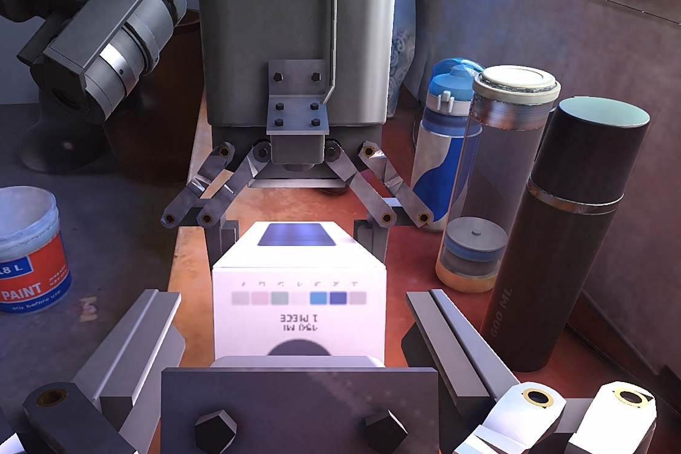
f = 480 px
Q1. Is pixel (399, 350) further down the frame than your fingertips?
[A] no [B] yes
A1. B

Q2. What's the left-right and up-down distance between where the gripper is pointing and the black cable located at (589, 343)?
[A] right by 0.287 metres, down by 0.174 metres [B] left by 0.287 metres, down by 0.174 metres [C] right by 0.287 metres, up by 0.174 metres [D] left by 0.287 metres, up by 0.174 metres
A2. A

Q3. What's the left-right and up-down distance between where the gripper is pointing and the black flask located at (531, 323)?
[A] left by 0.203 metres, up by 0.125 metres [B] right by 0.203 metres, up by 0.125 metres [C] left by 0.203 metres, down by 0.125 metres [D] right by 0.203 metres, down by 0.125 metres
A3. D

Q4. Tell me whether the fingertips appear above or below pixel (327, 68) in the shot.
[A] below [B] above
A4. A

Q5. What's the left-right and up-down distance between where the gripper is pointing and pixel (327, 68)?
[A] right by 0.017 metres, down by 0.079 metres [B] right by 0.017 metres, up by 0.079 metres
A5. B

